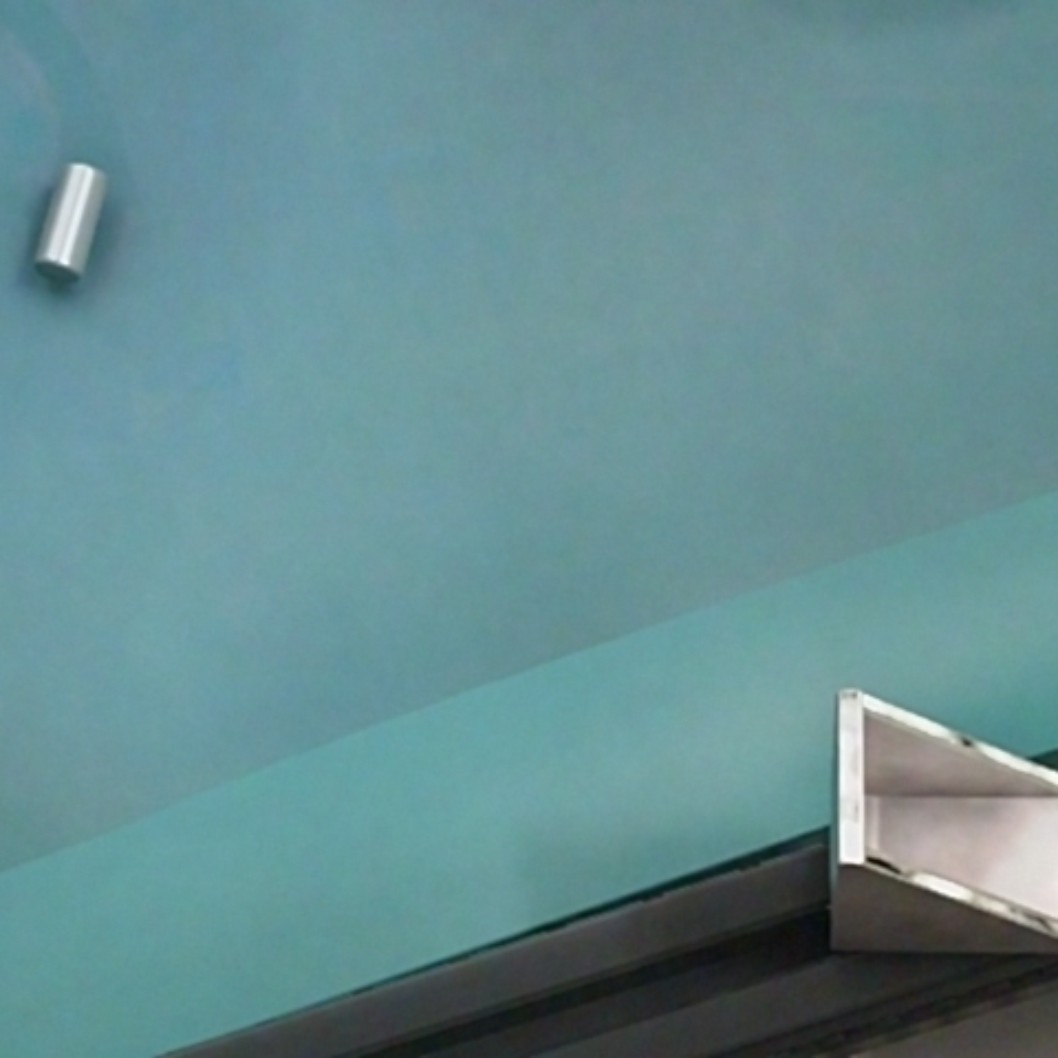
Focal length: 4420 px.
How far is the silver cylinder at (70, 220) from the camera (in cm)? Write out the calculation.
Real size ≈ 1.5 cm
Edge pixels: (54, 281), (86, 165)
Size in pixels = √((86 − 54)² + (281 − 165)²) = 120 px
Distance from the camera = focal length × real size ÷ size in pixels = 4420 × 1.5 ÷ 120 = 55.2 cm
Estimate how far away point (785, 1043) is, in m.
0.477
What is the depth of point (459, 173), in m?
0.536
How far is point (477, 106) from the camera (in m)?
0.539
